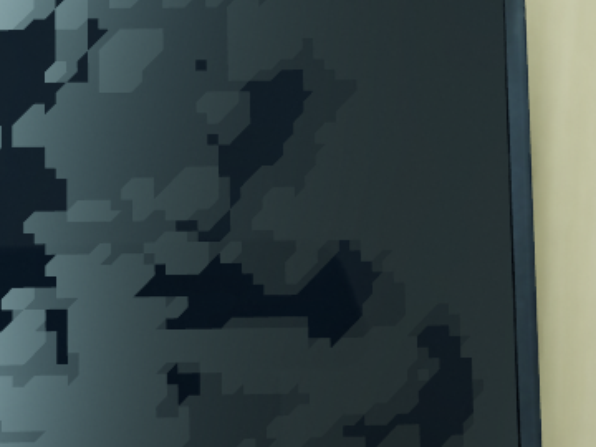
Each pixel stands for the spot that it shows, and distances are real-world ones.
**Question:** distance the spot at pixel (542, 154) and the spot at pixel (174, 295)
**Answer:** Approx. 54 millimetres.

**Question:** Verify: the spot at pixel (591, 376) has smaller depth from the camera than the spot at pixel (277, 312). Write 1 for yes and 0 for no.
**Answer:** 0

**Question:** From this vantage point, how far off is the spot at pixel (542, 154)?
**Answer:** Approx. 129 millimetres.

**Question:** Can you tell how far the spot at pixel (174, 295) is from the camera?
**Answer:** Approx. 96 millimetres.

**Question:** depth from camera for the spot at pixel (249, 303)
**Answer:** Approx. 97 millimetres.

